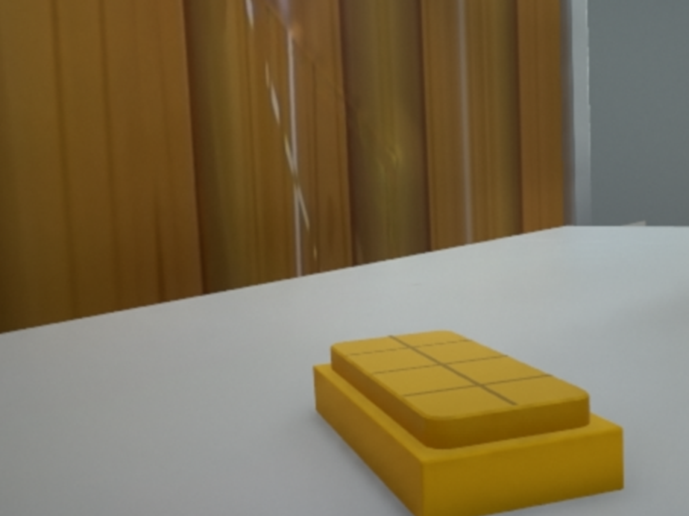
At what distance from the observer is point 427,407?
126mm

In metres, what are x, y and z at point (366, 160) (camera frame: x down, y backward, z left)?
(-0.060, -0.544, -0.014)

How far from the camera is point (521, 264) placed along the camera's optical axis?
39.1cm

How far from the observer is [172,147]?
438mm

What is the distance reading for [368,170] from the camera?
0.545 metres

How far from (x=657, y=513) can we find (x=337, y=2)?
44.6cm

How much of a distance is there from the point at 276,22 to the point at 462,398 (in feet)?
1.280

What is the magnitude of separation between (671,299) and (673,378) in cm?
10.2

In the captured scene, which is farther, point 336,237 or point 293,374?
point 336,237

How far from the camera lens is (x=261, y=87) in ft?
1.572

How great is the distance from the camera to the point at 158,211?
43.5 centimetres

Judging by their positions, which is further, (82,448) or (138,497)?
(82,448)

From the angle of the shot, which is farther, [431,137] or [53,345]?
[431,137]

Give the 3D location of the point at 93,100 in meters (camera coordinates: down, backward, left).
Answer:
(-0.071, -0.409, 0.114)

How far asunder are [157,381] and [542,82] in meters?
0.539

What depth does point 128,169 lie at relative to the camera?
423mm

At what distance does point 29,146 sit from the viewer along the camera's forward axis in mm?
390

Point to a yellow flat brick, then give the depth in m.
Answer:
[446,456], 0.119 m
